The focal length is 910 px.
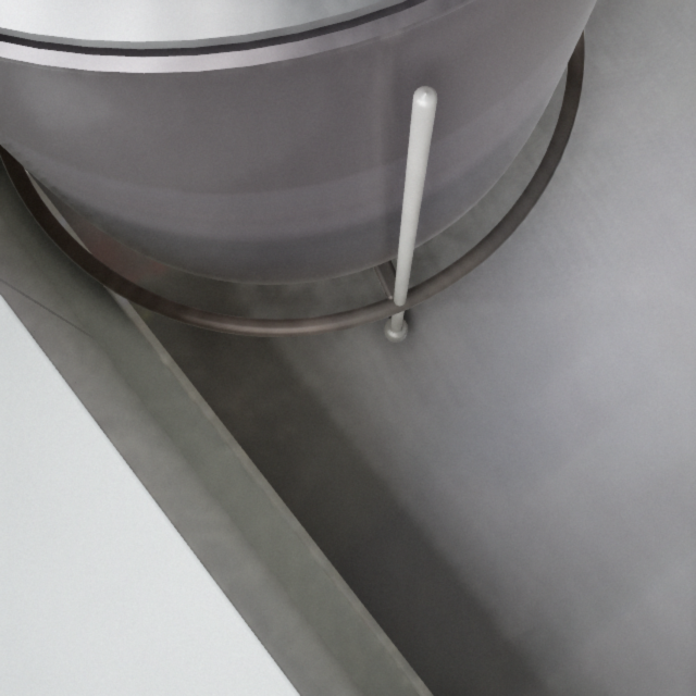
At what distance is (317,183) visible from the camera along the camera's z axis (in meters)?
0.222

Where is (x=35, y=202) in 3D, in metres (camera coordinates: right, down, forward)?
(-0.120, -0.056, 0.350)

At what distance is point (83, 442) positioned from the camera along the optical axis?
0.244 m

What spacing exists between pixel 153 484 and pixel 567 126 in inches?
8.19

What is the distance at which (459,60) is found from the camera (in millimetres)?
185

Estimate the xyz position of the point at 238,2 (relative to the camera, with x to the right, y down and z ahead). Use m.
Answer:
(-0.017, -0.054, 0.143)

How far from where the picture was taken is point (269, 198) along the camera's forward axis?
228mm

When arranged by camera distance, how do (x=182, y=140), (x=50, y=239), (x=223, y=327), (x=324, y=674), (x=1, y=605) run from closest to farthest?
1. (x=182, y=140)
2. (x=1, y=605)
3. (x=324, y=674)
4. (x=223, y=327)
5. (x=50, y=239)

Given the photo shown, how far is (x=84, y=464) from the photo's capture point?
243 millimetres

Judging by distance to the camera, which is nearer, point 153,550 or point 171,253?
point 153,550

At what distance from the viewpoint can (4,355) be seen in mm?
249

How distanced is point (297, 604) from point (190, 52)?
0.234m

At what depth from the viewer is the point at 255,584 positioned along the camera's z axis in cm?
28.6

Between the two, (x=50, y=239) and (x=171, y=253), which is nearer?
(x=171, y=253)

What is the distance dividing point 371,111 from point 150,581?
0.132m

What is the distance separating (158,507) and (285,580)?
4.28 inches

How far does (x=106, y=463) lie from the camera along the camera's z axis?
243mm
